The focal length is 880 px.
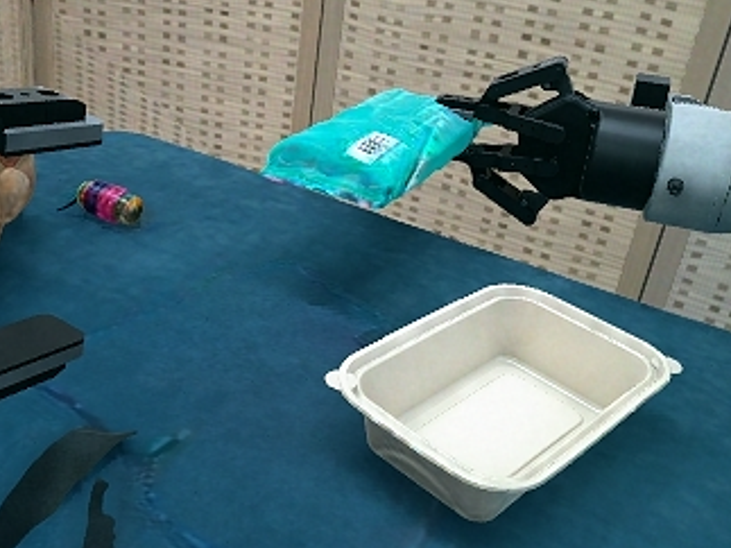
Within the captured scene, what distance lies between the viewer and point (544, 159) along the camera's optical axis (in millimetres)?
671

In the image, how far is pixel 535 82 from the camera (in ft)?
2.14

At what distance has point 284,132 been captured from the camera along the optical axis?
123.4cm

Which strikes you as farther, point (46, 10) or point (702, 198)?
point (46, 10)

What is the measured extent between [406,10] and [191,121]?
1.187 feet

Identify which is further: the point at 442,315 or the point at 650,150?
the point at 650,150

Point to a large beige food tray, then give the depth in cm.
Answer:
(462, 372), 56.3 cm

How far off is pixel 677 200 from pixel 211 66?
2.517ft

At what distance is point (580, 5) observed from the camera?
101.1cm

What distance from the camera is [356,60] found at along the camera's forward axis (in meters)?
1.15

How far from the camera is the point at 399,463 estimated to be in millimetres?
475

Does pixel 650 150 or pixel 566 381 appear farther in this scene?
pixel 650 150

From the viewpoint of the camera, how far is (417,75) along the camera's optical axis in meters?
1.12

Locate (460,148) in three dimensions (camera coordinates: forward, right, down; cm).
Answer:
(67.1, 7.2, -9.5)

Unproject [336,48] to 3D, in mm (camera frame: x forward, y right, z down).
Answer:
(1154, -39, -297)

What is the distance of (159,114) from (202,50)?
123 mm

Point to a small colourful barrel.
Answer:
[125, 204]

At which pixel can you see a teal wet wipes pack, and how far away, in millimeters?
(406, 125), 635 millimeters

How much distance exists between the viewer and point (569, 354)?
56.8cm

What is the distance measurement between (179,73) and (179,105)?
47 millimetres
